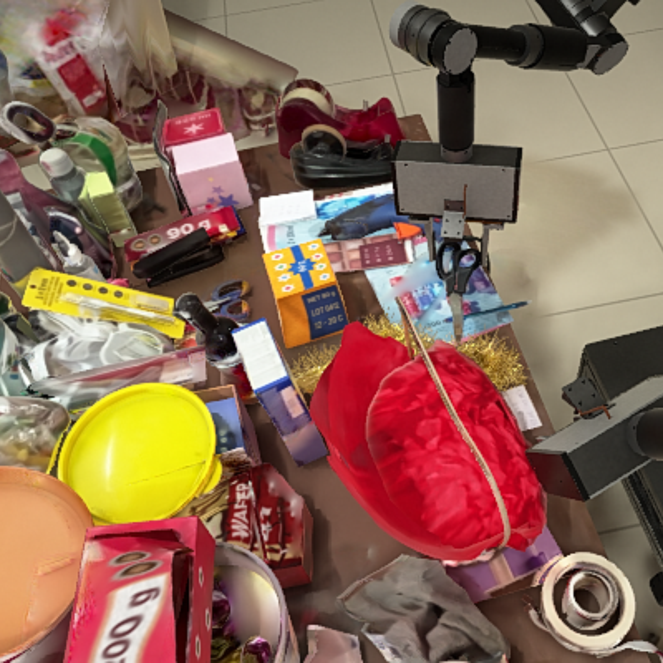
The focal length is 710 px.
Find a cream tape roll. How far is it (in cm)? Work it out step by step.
Location: (589, 645)
Endpoints: (573, 650), (632, 593)
Size in the image = √((632 − 573)² + (650 − 593)²) = 82 px
Real size ≈ 9.1 cm
Depth = focal length × real size / size in the image = 710 × 9.1 / 82 = 78.8 cm
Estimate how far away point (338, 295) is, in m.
0.992
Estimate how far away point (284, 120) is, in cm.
125.9
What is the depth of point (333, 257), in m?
1.136
